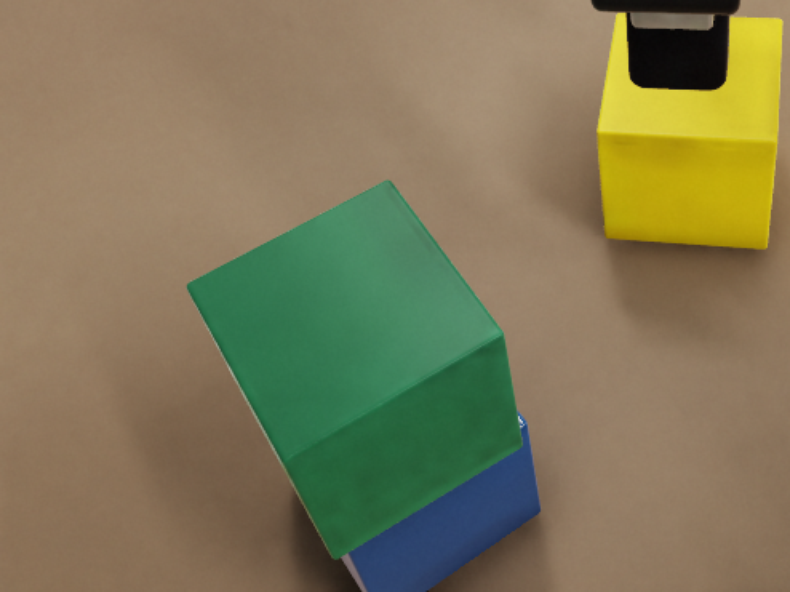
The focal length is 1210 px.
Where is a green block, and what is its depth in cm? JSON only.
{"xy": [347, 352], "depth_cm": 23.3}
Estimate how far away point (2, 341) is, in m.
0.364
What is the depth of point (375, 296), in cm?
24.0
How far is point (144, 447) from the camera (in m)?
0.336
